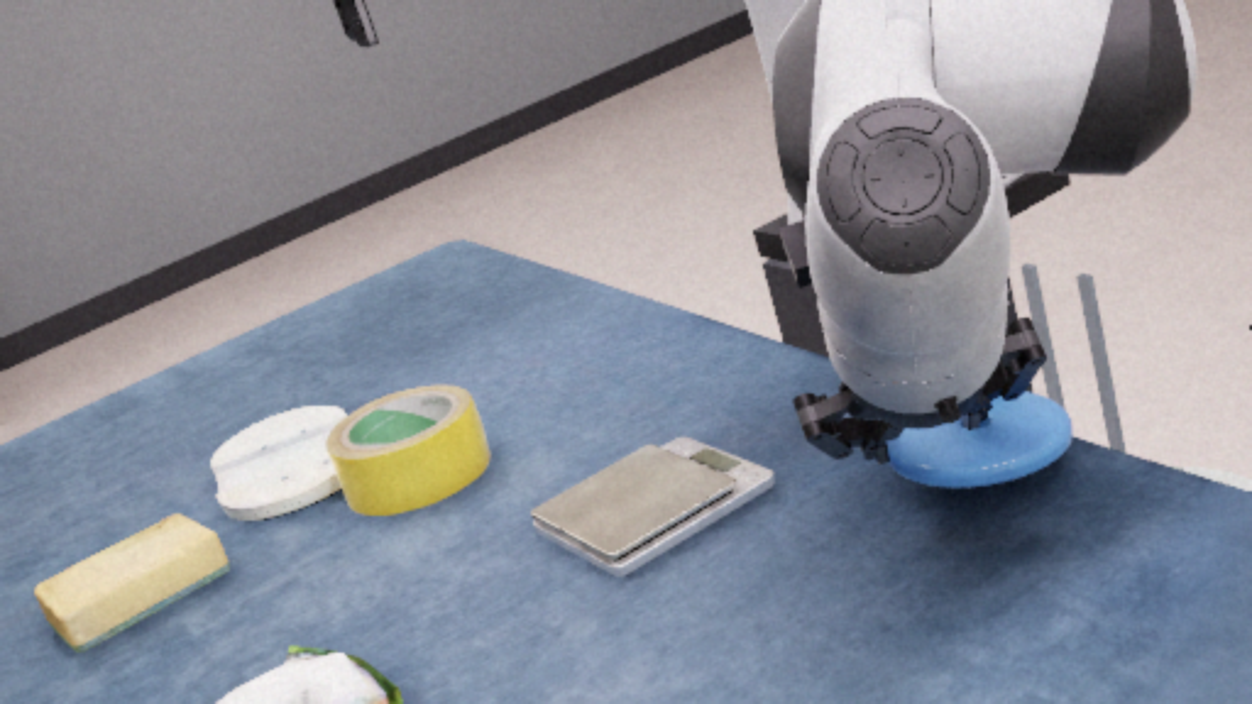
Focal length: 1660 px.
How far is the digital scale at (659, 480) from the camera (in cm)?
110.1
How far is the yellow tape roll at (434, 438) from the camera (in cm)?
116.4
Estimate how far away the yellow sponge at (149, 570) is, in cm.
107.8
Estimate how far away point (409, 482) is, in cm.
114.9
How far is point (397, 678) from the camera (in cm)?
96.0
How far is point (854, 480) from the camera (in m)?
1.020
